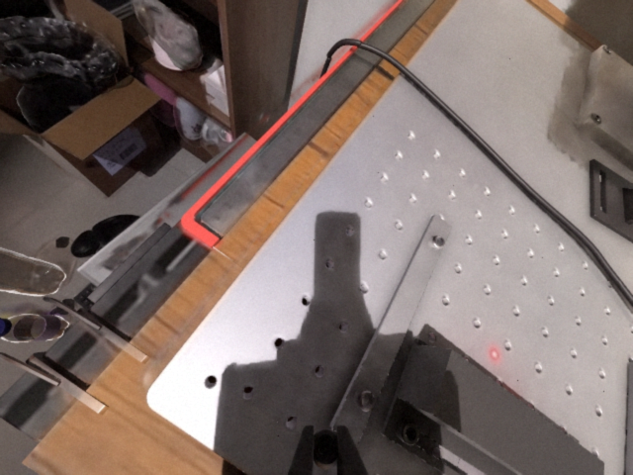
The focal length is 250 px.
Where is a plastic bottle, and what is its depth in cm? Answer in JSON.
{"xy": [16, 269], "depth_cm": 60.1}
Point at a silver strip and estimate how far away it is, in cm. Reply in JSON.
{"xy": [411, 295], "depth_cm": 15.1}
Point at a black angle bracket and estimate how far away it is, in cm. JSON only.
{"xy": [423, 391], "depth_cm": 11.8}
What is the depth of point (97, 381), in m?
0.117
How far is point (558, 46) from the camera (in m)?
0.313
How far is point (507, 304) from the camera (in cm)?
17.3
